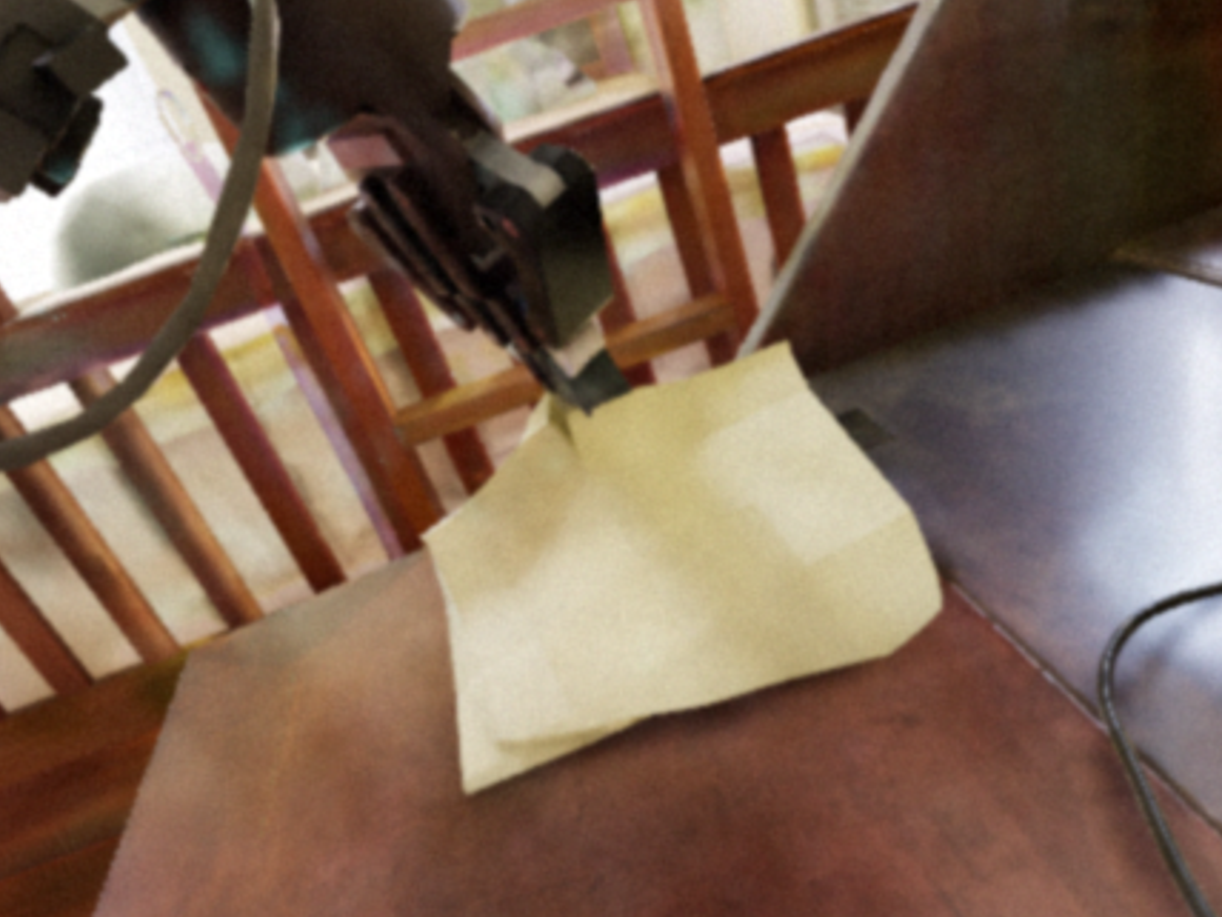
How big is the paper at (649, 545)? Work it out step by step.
Real size ≈ 16.6 cm
Edges: (445, 613), (875, 470)
Size in the image = sqrt((875 - 445)^2 + (613 - 470)^2) = 453 px
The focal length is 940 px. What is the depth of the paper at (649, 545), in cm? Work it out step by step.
Depth = focal length * real size / size in the image = 940 * 16.6 / 453 = 34.4 cm
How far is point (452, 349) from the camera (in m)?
0.999
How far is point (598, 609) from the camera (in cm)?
32.8
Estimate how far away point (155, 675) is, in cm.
104.9
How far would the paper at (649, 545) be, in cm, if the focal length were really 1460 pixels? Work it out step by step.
Depth = focal length * real size / size in the image = 1460 * 16.6 / 453 = 53.5 cm
